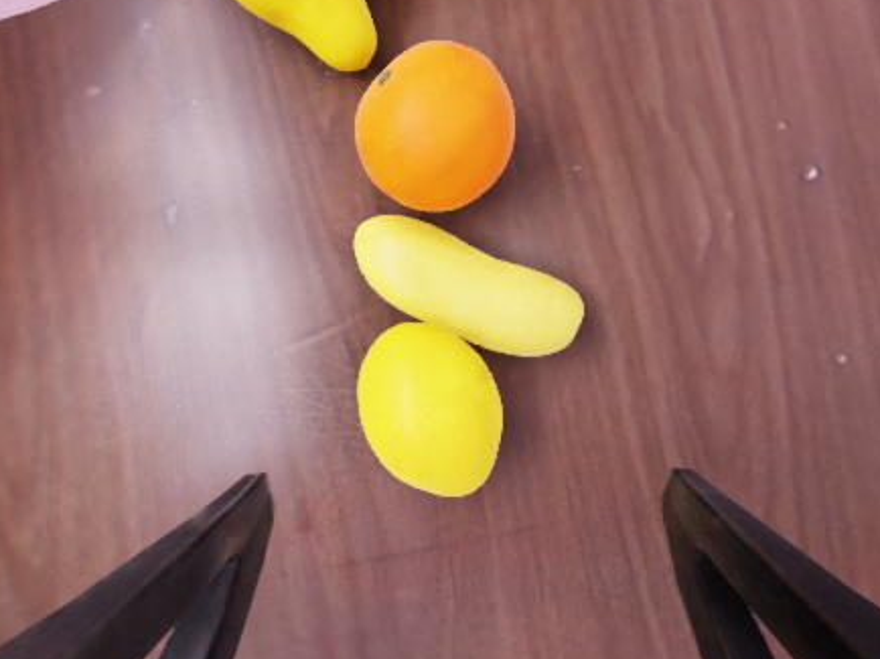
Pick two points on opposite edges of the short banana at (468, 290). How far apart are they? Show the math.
Real span: about 11.1 cm
Opposite edges: (355, 242), (573, 336)
Span in pixels = sqrt((573 - 355)^2 + (336 - 242)^2) = 237 px
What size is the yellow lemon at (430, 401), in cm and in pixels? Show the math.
Real span: about 6.5 cm
Opposite edges: (410, 484), (449, 330)
Span in pixels = sqrt((449 - 410)^2 + (484 - 330)^2) = 159 px
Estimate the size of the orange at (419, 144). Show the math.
Real span: about 6.8 cm
Opposite edges: (378, 186), (495, 69)
Span in pixels = sqrt((495 - 378)^2 + (186 - 69)^2) = 165 px
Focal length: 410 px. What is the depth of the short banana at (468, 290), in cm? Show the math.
Distance from the camera = focal length * real span / span in pixels = 410 * 11.1 / 237 = 19.2 cm
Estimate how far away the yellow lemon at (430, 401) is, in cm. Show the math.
Distance from the camera = focal length * real span / span in pixels = 410 * 6.5 / 159 = 16.8 cm
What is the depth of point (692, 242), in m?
0.228
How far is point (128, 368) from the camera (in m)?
0.213
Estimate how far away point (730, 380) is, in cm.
22.6
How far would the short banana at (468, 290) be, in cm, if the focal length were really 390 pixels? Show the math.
Distance from the camera = focal length * real span / span in pixels = 390 * 11.1 / 237 = 18.3 cm
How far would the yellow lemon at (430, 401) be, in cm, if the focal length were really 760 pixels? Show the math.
Distance from the camera = focal length * real span / span in pixels = 760 * 6.5 / 159 = 31.1 cm
